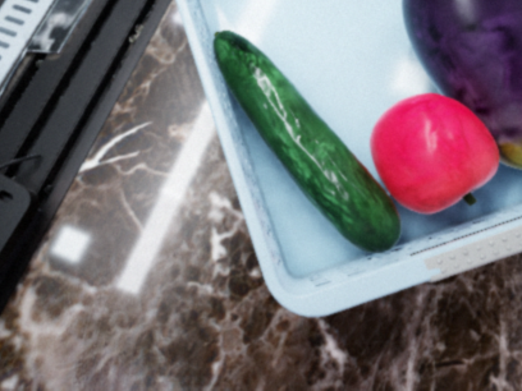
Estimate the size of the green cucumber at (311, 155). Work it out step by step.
Real size ≈ 17.0 cm
Edge pixels: (213, 41), (391, 247)
Apparent size = √((391 - 213)² + (247 - 41)²) = 272 px
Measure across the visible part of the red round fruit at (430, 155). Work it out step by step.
Real size ≈ 5.9 cm
Edge pixels: (385, 186), (482, 121)
Apparent size = √((482 - 385)² + (186 - 121)²) = 117 px
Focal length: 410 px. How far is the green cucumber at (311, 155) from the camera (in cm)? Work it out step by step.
Distance from the camera = focal length × real size / apparent size = 410 × 17.0 / 272 = 25.6 cm
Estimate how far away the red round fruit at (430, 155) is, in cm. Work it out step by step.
Distance from the camera = focal length × real size / apparent size = 410 × 5.9 / 117 = 20.7 cm
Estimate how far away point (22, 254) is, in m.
0.268
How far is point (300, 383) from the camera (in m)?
0.233
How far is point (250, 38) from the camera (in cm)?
30.0
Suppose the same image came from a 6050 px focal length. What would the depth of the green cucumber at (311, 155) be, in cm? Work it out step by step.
Distance from the camera = focal length × real size / apparent size = 6050 × 17.0 / 272 = 378.1 cm
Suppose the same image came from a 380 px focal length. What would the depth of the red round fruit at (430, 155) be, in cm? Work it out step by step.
Distance from the camera = focal length × real size / apparent size = 380 × 5.9 / 117 = 19.2 cm
